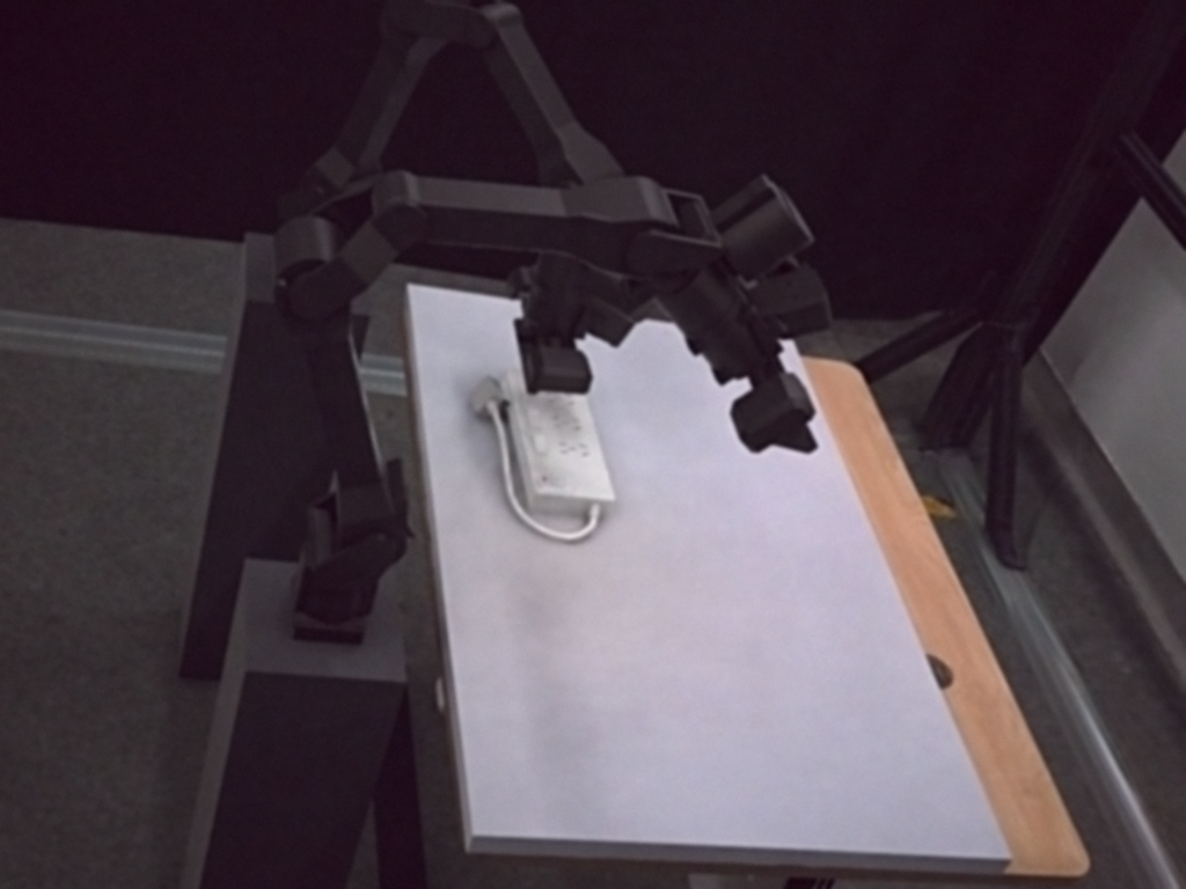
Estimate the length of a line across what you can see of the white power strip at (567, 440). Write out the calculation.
Real span ≈ 9.1 cm
Edge pixels: (516, 452), (596, 434)
Apparent span = sqrt((596 - 516)^2 + (452 - 434)^2) = 82 px
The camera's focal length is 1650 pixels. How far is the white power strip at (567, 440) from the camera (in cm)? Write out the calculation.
Distance from the camera = focal length * real span / apparent span = 1650 * 9.1 / 82 = 183.1 cm
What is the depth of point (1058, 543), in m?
3.00
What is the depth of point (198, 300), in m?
2.87
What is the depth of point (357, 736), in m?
1.48
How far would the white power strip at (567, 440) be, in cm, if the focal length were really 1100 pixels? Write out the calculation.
Distance from the camera = focal length * real span / apparent span = 1100 * 9.1 / 82 = 122.1 cm
